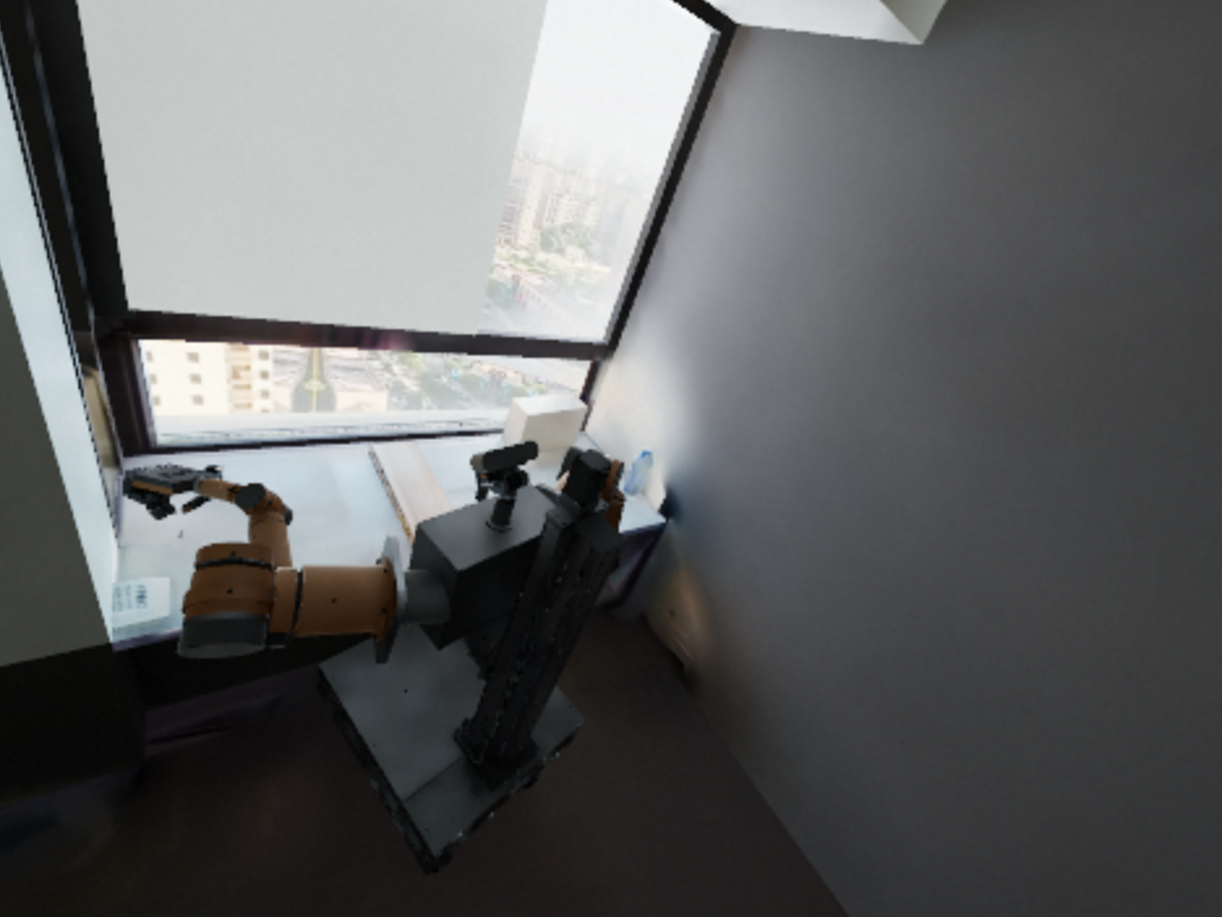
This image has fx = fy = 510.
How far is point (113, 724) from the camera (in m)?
1.316
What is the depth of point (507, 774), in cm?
135.2
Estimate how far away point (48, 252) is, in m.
0.947
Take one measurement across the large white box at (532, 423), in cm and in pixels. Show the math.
Physical size ≈ 39.2 cm
Opposite edges: (504, 426), (584, 419)
Size in the image = √((584 − 504)² + (426 − 419)²) = 80 px
